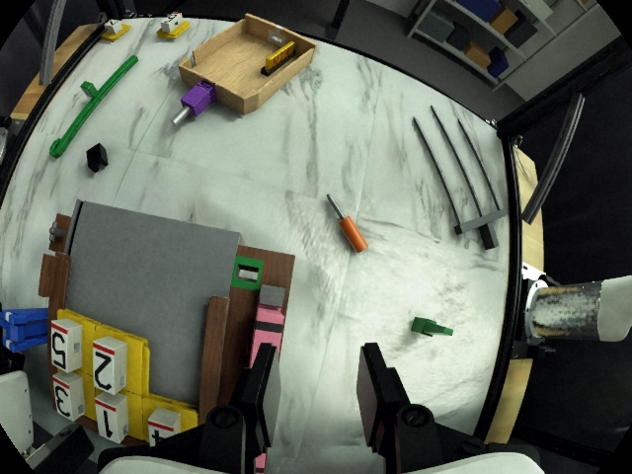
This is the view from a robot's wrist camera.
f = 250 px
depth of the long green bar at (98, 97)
Approximately 9.6 inches.
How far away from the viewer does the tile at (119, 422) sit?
Approximately 4.5 inches.
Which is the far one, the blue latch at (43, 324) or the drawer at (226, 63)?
The drawer.
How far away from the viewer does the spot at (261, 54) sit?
Approximately 12.8 inches.
